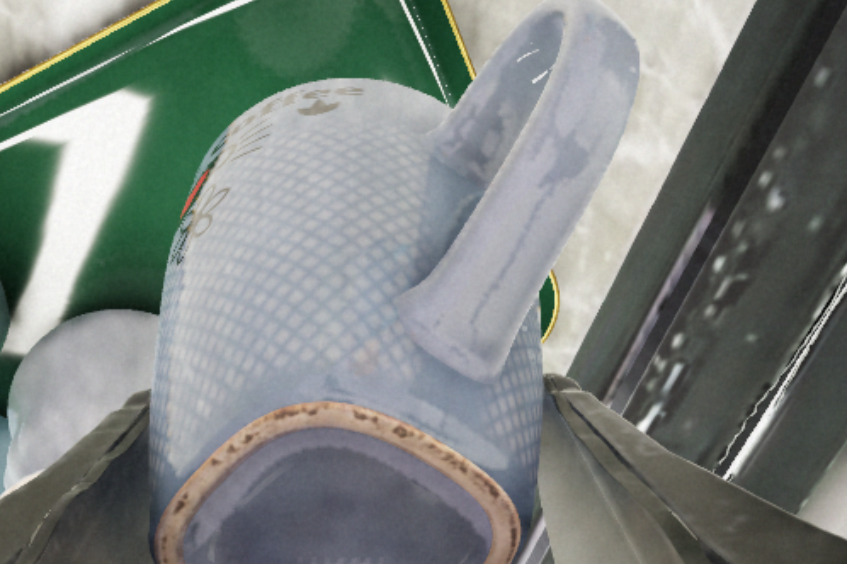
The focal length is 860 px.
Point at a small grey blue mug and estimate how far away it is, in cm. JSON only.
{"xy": [291, 272], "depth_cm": 11.2}
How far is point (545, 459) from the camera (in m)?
0.139
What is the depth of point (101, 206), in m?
0.320
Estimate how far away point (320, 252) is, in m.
0.114
